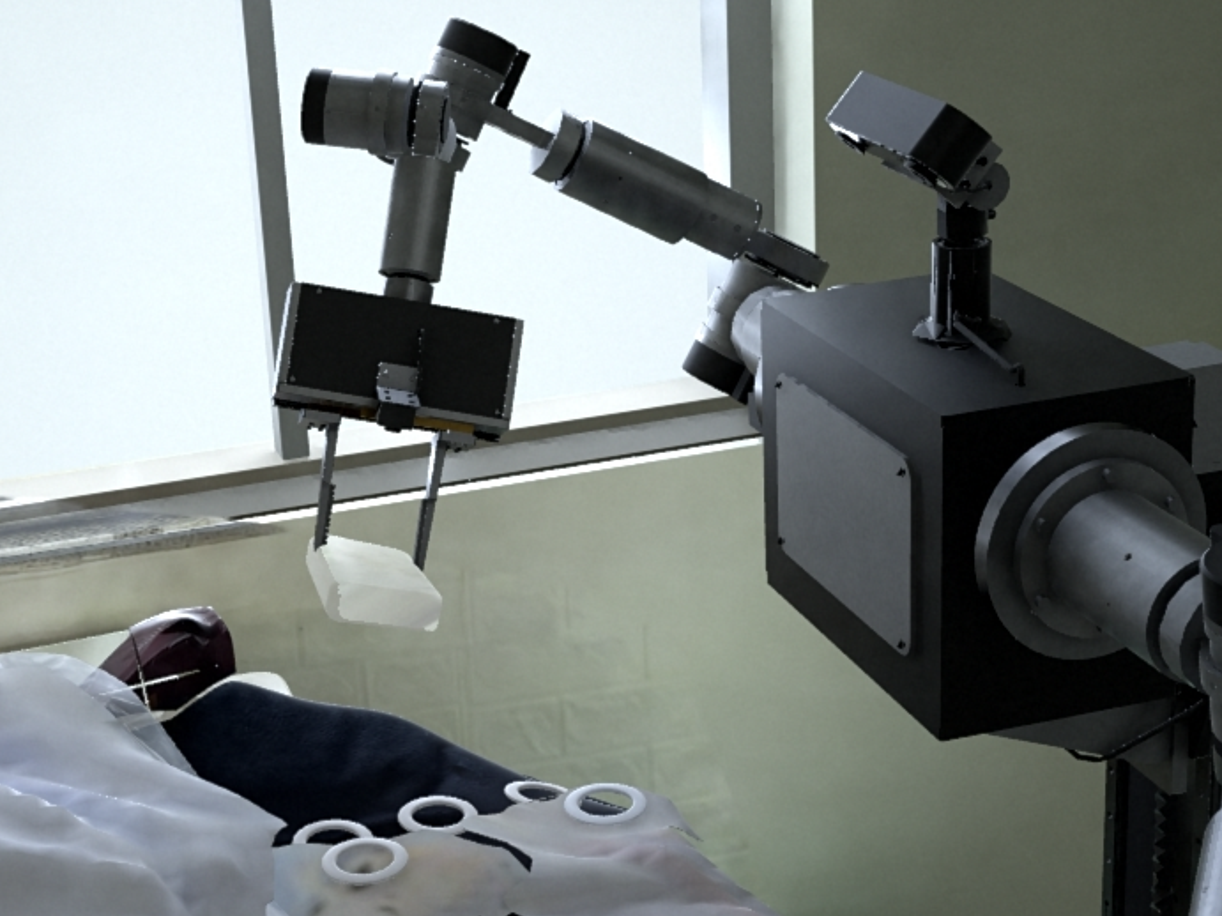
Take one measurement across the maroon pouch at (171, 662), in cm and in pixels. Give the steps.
Real size ≈ 6.8 cm
Endpoints: (145, 620), (194, 697)
Size in pixels = √((194 - 145)² + (697 - 620)²) = 91 px
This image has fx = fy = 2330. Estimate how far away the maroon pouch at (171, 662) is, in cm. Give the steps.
Depth = focal length × real size / size in pixels = 2330 × 6.8 / 91 = 174.1 cm
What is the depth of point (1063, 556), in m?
1.437
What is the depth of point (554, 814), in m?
1.602
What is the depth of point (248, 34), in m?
2.379
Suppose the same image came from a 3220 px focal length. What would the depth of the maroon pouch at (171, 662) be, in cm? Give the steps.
Depth = focal length × real size / size in pixels = 3220 × 6.8 / 91 = 240.6 cm
